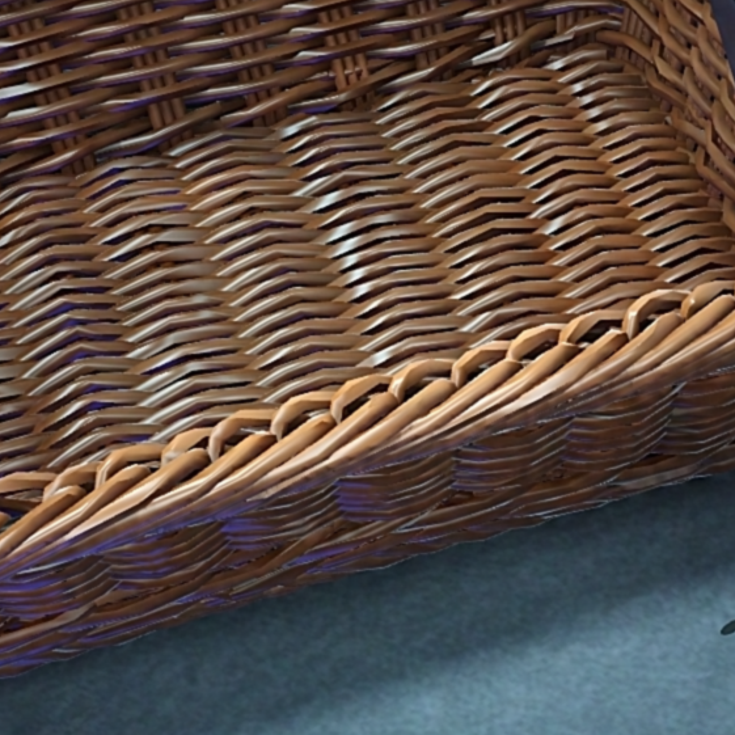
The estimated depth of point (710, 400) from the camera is 49 centimeters.
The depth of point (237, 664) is 51 centimeters.
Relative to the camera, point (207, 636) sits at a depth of 52 centimeters.
